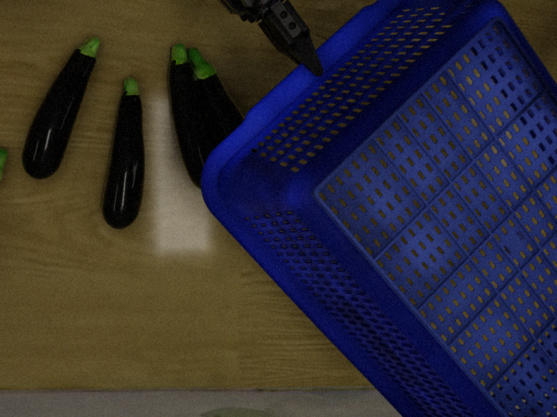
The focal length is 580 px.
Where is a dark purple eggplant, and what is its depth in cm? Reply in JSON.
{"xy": [82, 62], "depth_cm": 60.4}
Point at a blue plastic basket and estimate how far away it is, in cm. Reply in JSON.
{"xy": [417, 355], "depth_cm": 40.2}
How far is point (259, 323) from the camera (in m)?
0.714
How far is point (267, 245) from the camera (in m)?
0.444
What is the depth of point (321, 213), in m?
0.360
